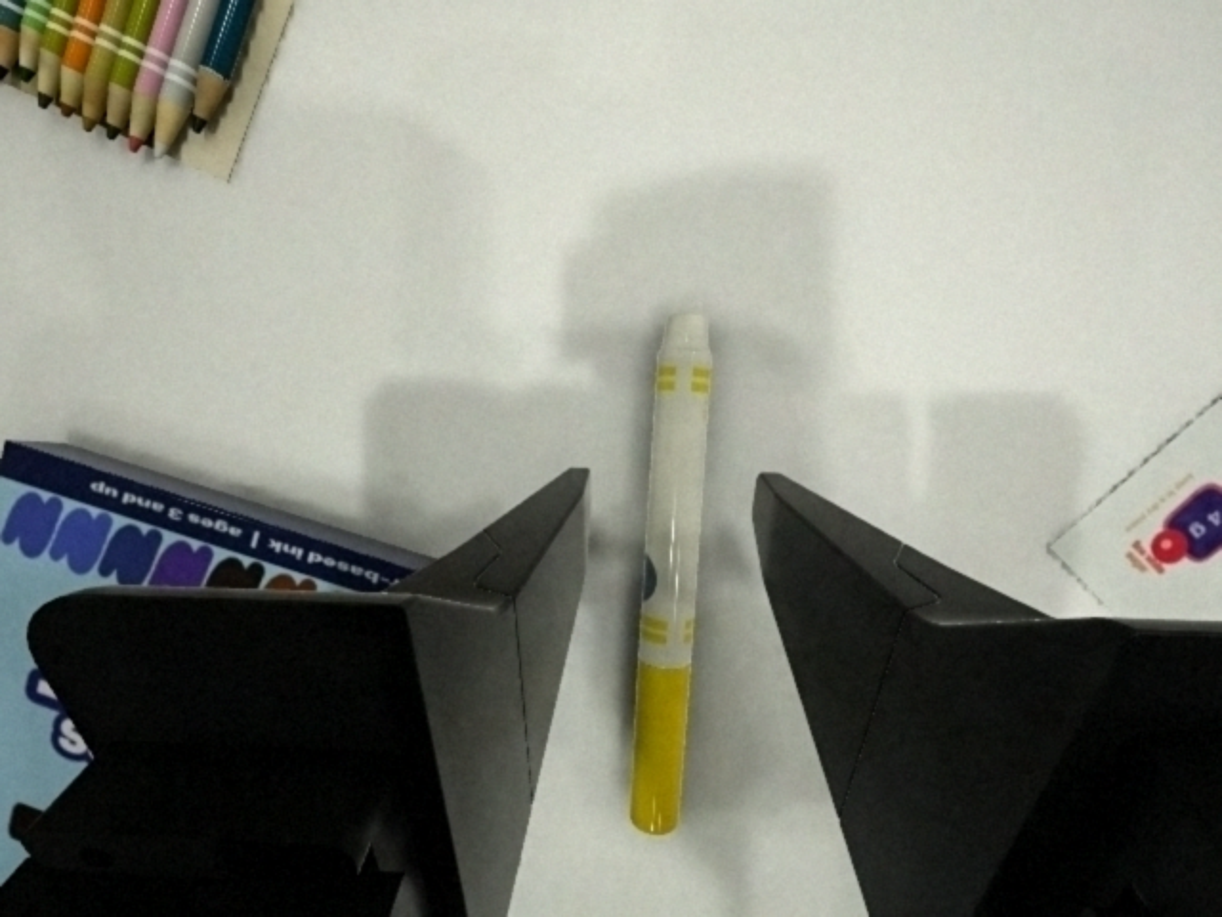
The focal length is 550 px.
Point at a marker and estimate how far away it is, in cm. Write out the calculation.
Position in the image: (686, 375)
Edges: (663, 668), (687, 313)
Size in the image = √((687 − 663)² + (668 − 313)²) = 356 px
Real size ≈ 9.2 cm
Distance = focal length × real size / size in the image = 550 × 9.2 / 356 = 14.2 cm
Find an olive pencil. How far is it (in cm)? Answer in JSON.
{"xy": [128, 56], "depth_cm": 15.3}
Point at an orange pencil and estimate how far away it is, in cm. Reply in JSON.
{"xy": [75, 71], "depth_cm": 15.5}
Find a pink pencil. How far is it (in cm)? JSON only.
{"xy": [159, 62], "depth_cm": 15.3}
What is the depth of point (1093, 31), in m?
0.144
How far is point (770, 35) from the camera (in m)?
0.149
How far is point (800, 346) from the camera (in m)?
0.153
